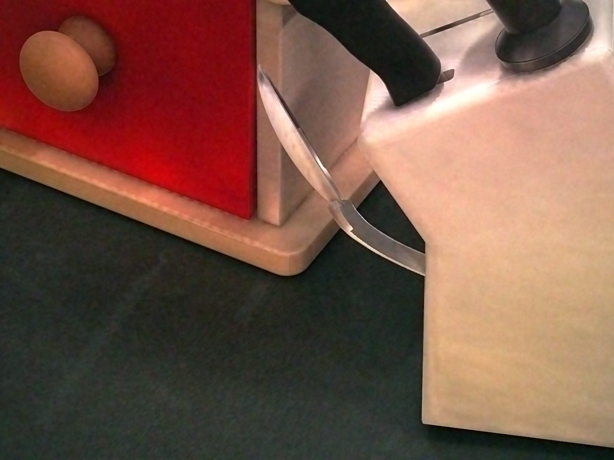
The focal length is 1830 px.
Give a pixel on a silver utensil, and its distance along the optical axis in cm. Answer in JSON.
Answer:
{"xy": [289, 122], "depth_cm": 44.6}

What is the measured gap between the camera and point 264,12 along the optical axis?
0.509 meters

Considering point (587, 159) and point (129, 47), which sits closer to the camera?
point (587, 159)

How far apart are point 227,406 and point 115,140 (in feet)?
0.330

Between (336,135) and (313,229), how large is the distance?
35 mm

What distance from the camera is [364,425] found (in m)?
0.512

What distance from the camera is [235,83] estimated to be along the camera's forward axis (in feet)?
1.731

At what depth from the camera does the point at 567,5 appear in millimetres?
424

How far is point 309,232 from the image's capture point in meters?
0.557

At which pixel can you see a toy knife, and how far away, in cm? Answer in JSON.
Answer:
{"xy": [376, 47], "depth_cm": 43.0}

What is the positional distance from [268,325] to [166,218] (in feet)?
0.168

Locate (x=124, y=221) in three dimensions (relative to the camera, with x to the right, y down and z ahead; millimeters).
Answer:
(-57, -3, 575)

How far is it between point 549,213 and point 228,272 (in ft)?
0.452

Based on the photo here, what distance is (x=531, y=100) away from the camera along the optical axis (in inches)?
16.88

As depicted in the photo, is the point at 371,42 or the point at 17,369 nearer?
the point at 371,42

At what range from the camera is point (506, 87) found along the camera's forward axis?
1.405ft

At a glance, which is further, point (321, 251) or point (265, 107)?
point (321, 251)

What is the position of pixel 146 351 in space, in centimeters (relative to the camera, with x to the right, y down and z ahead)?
(-4.7, 3.5, 53.1)

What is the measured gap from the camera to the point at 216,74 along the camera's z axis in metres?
0.529
